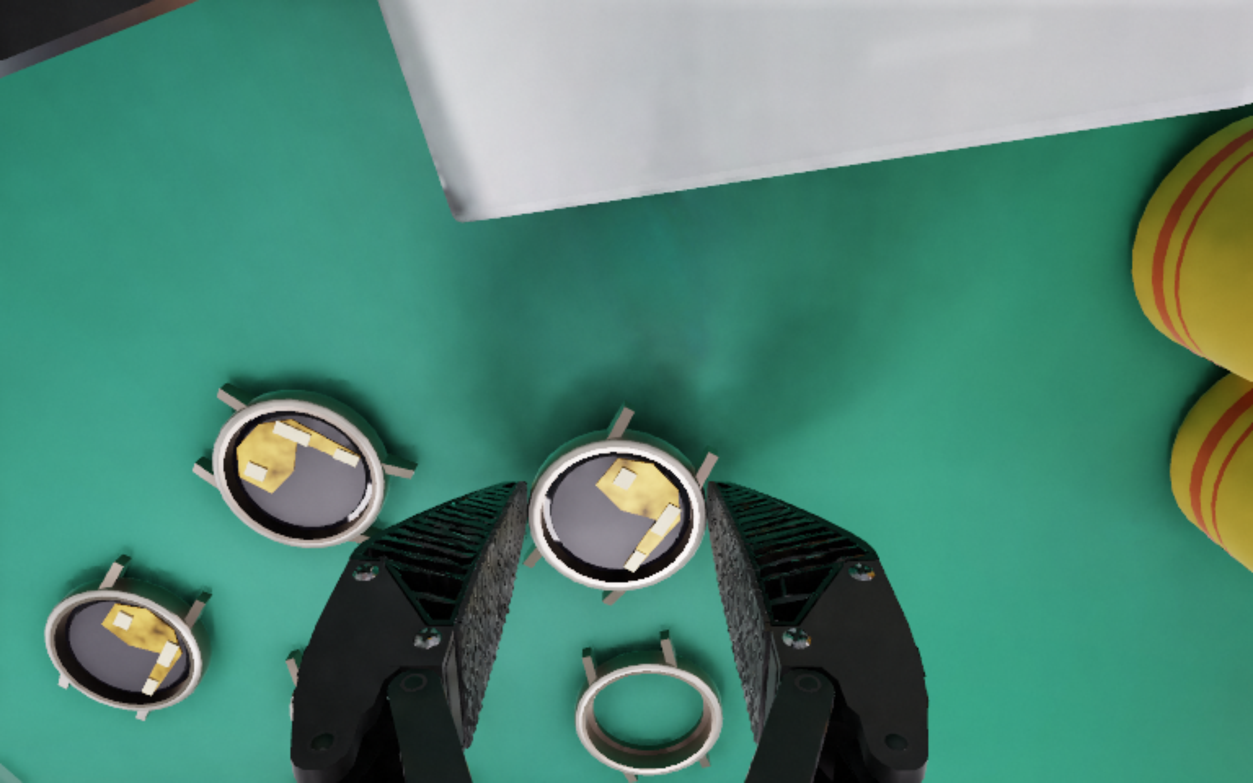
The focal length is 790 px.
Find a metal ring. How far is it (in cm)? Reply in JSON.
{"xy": [674, 754], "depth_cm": 24.7}
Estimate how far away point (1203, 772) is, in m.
0.26
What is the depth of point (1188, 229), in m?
0.17
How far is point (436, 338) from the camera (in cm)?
19.8
